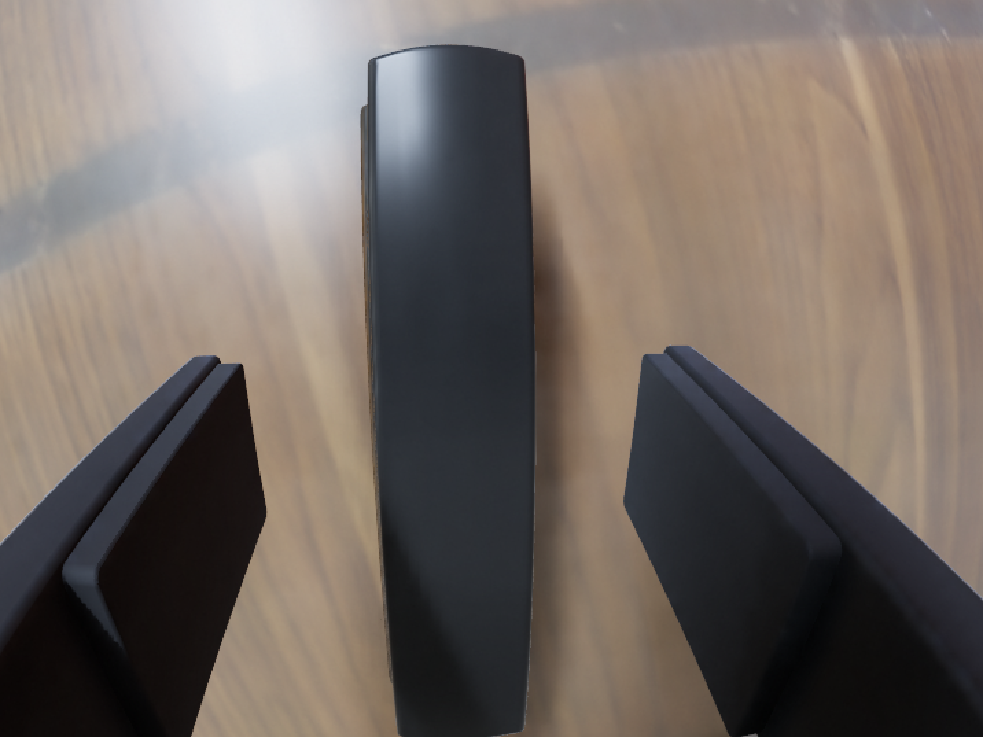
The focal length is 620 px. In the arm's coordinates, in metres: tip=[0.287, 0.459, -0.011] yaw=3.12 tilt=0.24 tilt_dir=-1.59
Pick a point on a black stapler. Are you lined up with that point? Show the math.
Black stapler: at (459, 516)
Spot straight below the gripper: (441, 405)
Gap right in the image: about 0.002 m
Gap up in the image: about -0.020 m
Image right, in the arm's axes = (cos(yaw), sin(yaw)) = (cos(3.12), sin(3.12)) = (-1.000, 0.022)
Image up, in the arm's axes = (-sin(yaw), cos(yaw)) = (-0.022, -1.000)
Move = gap right * image right + gap up * image up = 0.002 * (-1.000, 0.022) + (-0.020) * (-0.022, -1.000) = (-0.002, 0.020) m
Target = tip + move = (0.287, 0.459) + (-0.002, 0.020) = (0.285, 0.479) m
Length of the move = sqrt((-0.002)^2 + 0.020^2) = 0.02010 m
Lined up (within 0.02 m)? 0.02010 >= 0.02, so no
